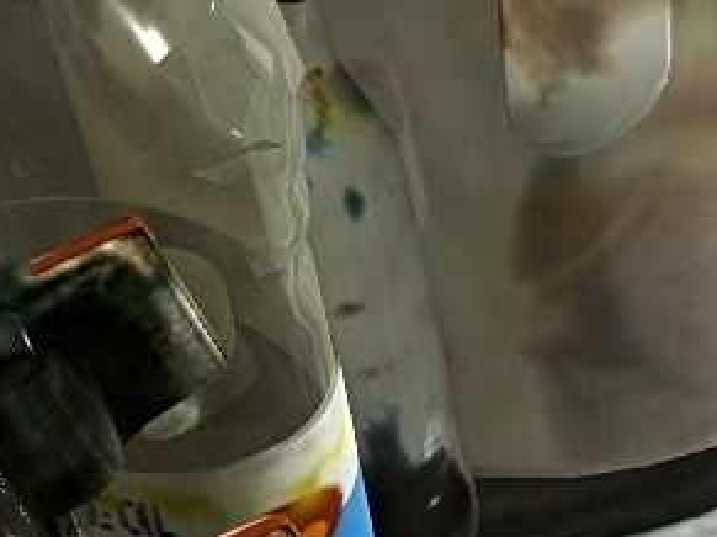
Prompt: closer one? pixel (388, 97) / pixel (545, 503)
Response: That would be pixel (388, 97).

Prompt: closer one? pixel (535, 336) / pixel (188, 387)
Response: pixel (188, 387)

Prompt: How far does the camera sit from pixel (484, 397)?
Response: It's 34.3 inches away.

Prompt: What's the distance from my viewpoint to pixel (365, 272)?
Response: Pixel (365, 272) sits about 32.3 inches away.

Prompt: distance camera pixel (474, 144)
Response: Somewhere near 31.5 inches.

